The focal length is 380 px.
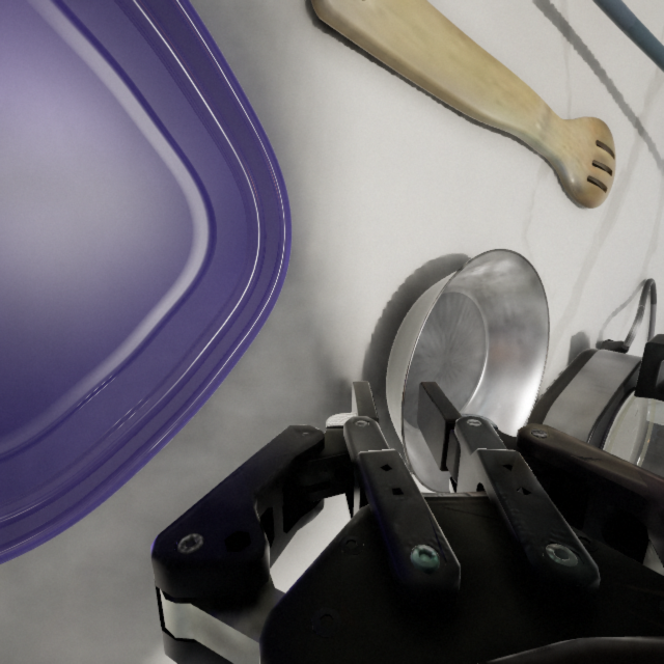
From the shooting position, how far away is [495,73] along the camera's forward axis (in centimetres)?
18.3

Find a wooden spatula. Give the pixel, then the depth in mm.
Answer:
(448, 49), 163 mm

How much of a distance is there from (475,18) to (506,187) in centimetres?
8.6

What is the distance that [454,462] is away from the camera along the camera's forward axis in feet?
0.416

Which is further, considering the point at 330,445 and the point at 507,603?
the point at 330,445

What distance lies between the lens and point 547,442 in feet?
0.374

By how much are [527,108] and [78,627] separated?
30.3cm

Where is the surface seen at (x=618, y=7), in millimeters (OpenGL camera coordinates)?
(157, 177, -205)

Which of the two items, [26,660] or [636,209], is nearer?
[26,660]

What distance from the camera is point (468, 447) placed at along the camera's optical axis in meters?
0.111

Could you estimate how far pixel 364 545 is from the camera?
0.259 ft

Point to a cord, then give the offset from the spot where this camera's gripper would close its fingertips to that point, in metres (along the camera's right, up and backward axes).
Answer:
(613,8), offset (0.126, 0.207, -0.035)

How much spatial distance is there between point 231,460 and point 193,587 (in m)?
0.079

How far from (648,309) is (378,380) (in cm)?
45.1

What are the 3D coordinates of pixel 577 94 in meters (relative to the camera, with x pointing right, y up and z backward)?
(0.166, 0.160, -0.254)

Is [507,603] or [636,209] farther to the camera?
[636,209]

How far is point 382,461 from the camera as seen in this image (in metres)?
0.096

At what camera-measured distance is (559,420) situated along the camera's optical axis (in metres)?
0.290

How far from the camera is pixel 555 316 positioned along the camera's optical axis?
303mm
